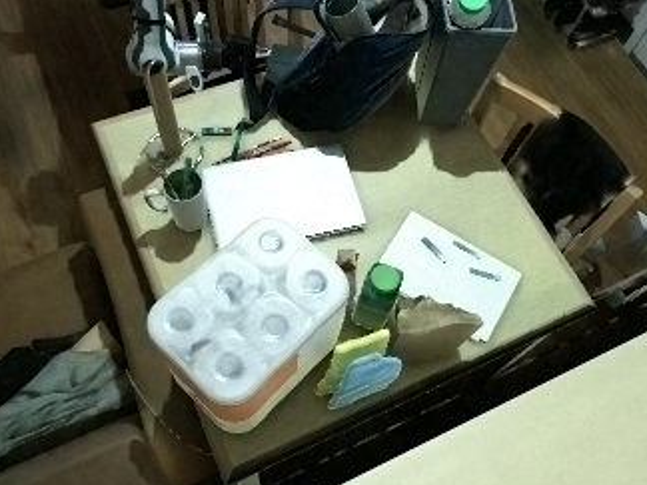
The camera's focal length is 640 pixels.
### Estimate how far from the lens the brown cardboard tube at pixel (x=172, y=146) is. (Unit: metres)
1.50 metres.

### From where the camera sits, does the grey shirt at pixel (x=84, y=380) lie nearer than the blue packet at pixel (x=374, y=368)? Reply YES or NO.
NO.

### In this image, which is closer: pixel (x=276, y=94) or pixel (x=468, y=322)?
Pixel (x=468, y=322).

